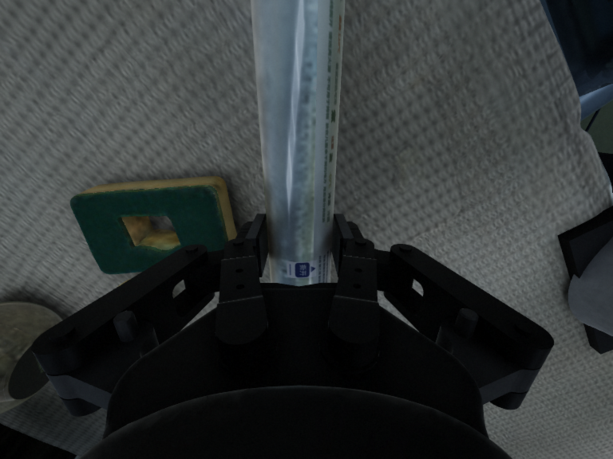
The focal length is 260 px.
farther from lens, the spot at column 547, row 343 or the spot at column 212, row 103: the spot at column 212, row 103
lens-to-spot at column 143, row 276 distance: 9.0 cm
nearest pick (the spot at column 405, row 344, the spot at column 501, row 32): the spot at column 405, row 344
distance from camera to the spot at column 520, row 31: 17.1 cm
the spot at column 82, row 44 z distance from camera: 17.2 cm
